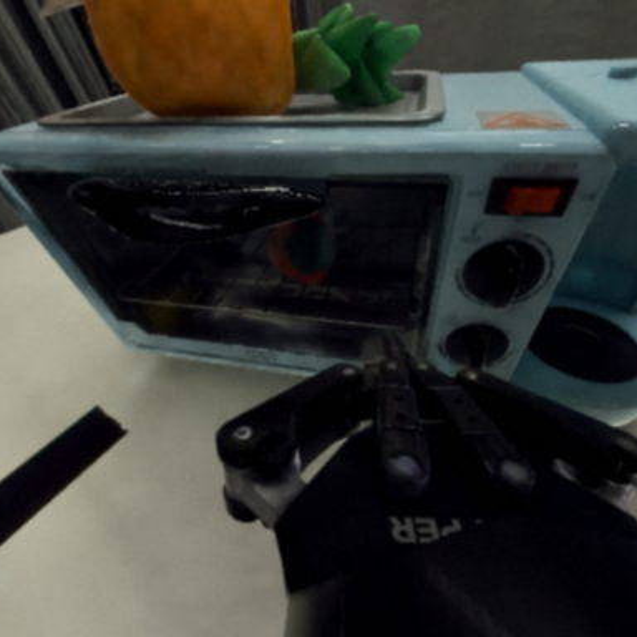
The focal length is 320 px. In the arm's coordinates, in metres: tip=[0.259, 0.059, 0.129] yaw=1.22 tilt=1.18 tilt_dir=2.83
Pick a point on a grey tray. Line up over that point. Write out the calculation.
Grey tray: at (412, 106)
Going straight down, the gripper lands at: (381, 436)
Error right in the image ≈ 0.026 m
Error up in the image ≈ 0.128 m
Image right, in the arm's axes = (cos(yaw), sin(yaw)) = (cos(1.22), sin(1.22)) = (0.344, 0.939)
Image up, in the arm's axes = (-sin(yaw), cos(yaw)) = (-0.939, 0.344)
Move = error right × image right + error up × image up = 0.026 × (0.344, 0.939) + 0.128 × (-0.939, 0.344) = (-0.111, 0.068) m
Goal = tip + move = (0.259, 0.059) + (-0.111, 0.068) = (0.148, 0.127) m
Distance to move = √((-0.111)² + 0.068²) = 0.130 m
Lined up before the move (within 0.02 m)? 0.130 ≥ 0.02, so no
